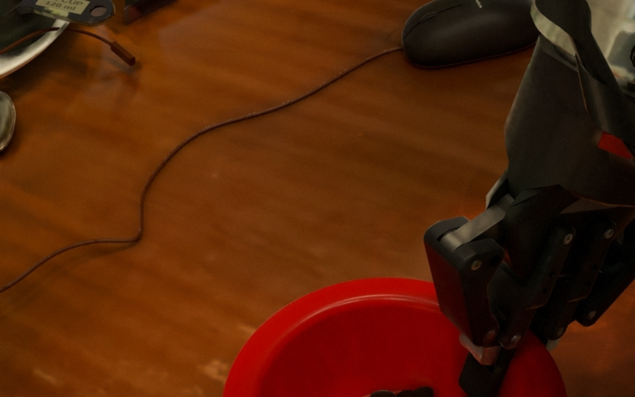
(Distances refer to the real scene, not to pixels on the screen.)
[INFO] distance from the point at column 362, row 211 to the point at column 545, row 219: 11.5 in.
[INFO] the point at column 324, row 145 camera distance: 33.3 in.
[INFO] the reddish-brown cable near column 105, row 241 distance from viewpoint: 31.1 in.
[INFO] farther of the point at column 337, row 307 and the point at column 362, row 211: The point at column 362, row 211.
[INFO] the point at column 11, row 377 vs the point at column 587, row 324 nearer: The point at column 587, row 324.
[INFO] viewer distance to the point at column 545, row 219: 20.0 in.
